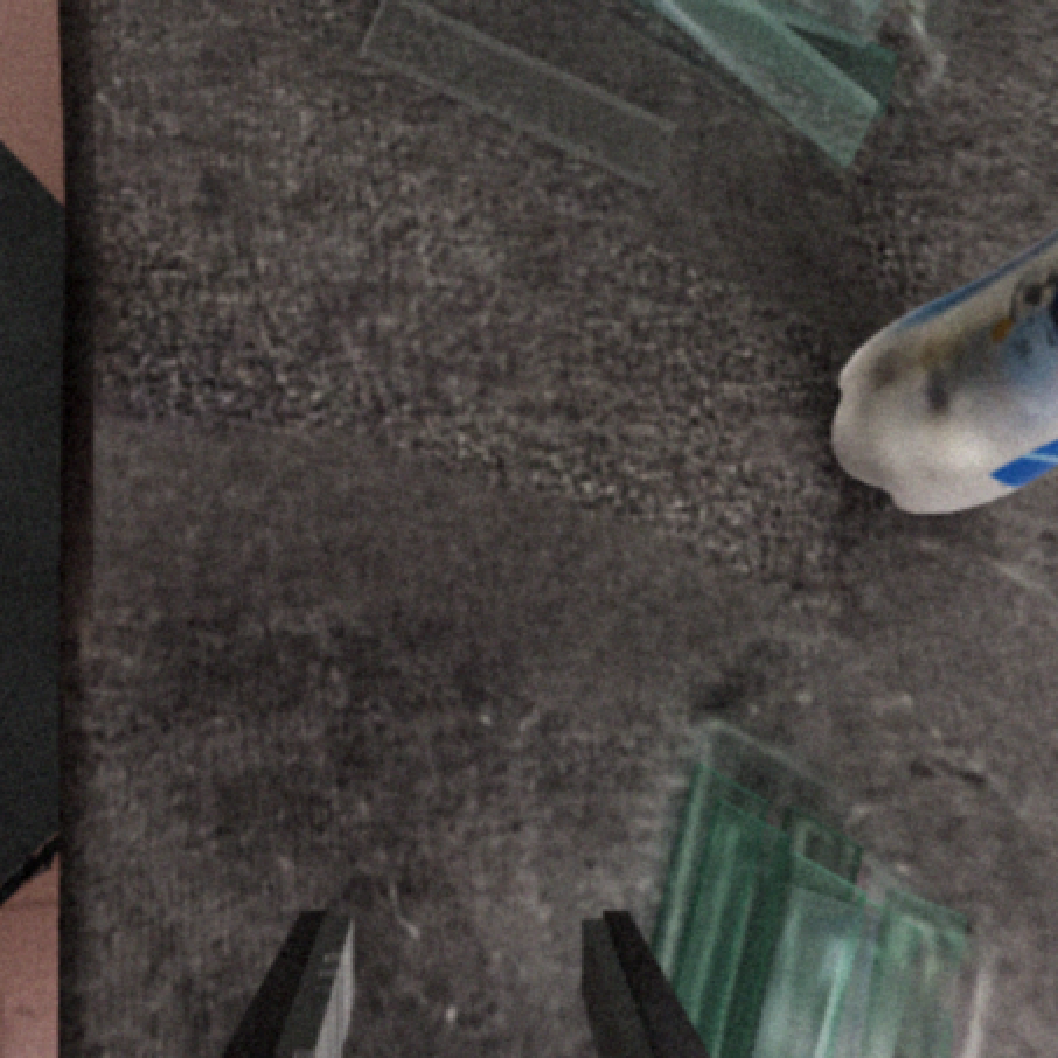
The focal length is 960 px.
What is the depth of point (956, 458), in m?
0.270
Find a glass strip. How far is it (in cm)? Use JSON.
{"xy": [743, 38], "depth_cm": 33.2}
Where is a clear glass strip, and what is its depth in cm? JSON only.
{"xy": [531, 108], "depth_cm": 31.2}
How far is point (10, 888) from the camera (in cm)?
65.0
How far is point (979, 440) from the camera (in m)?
0.260
